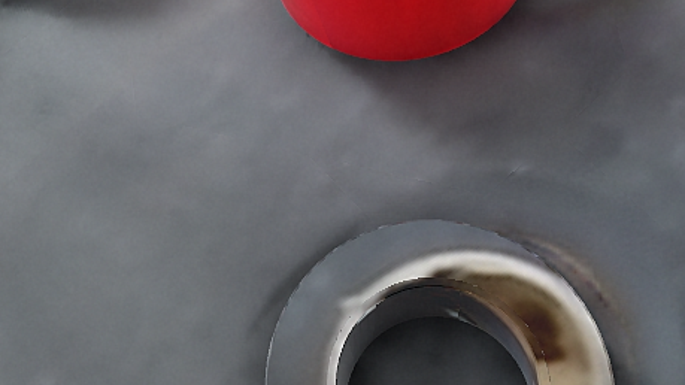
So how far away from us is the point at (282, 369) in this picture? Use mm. ~195 mm
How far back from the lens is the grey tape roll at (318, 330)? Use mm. ~197 mm
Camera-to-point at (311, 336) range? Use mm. ~197 mm
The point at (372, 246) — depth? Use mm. ~201 mm
